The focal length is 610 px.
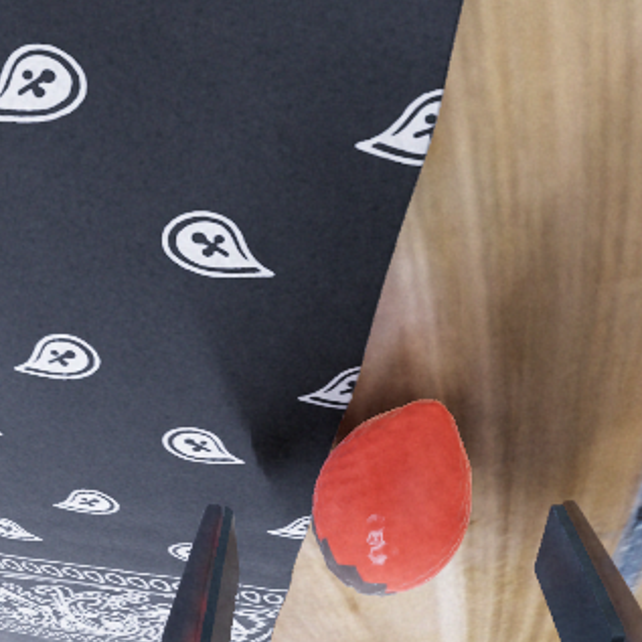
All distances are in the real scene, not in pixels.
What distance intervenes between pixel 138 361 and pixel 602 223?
0.354 ft

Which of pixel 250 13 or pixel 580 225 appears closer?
pixel 250 13

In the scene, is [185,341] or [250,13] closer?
[250,13]

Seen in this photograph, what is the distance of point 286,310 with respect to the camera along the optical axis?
0.131 meters

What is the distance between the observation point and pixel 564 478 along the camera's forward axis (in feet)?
0.585

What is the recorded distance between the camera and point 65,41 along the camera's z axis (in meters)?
0.091

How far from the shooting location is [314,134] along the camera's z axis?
0.105 meters

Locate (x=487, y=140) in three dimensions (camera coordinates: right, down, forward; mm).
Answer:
(30, -34, 107)

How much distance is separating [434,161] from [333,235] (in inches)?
0.96

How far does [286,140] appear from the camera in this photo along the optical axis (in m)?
0.105

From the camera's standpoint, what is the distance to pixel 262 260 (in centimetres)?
12.3

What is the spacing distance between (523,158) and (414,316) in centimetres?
4.4

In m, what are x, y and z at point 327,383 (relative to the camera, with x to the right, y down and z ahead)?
(0.001, 0.015, 0.146)

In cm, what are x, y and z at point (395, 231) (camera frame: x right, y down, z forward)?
(1.4, -1.7, 11.8)

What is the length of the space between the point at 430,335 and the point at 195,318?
0.053 m

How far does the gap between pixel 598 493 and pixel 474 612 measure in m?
0.102

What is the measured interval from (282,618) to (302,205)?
20.6cm

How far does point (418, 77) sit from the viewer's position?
0.097 meters

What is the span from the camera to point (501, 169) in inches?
4.38

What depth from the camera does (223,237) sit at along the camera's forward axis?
11.9 centimetres
